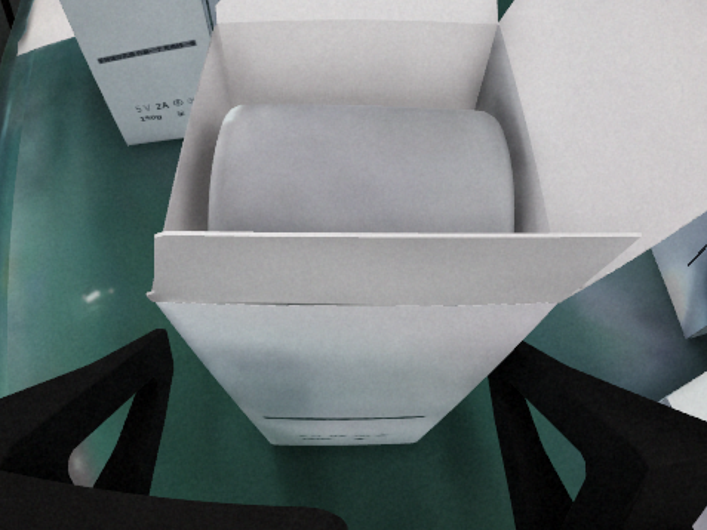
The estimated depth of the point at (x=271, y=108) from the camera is 11.2 centimeters.
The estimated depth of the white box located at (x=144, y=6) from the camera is 22.9 centimeters.
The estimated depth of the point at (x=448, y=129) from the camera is 10.8 centimeters.
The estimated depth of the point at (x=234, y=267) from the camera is 6.4 centimeters.
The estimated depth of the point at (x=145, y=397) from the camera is 13.2 centimeters.
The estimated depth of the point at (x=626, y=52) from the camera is 7.6 centimeters.
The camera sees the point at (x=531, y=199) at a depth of 10.2 centimeters.
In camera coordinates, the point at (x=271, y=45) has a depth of 12.3 centimeters.
